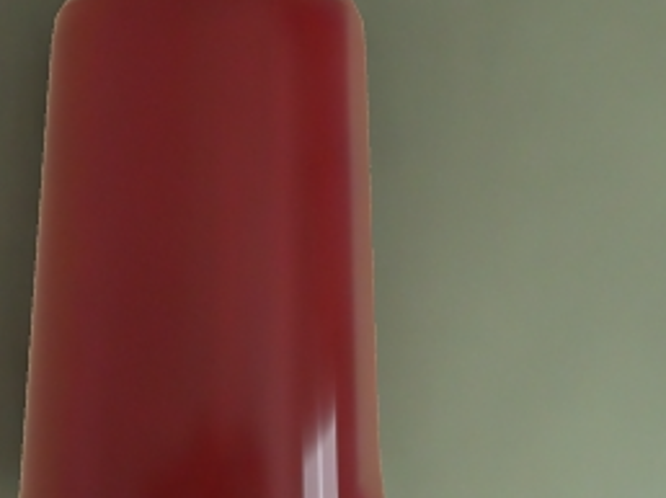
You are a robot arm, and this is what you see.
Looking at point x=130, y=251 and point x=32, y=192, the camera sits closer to point x=130, y=251.
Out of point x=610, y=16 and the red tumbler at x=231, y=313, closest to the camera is the red tumbler at x=231, y=313.
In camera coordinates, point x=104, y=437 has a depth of twenty centimetres.
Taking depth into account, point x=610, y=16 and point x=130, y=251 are sixteen centimetres apart.
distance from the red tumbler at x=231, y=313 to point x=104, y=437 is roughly four centimetres
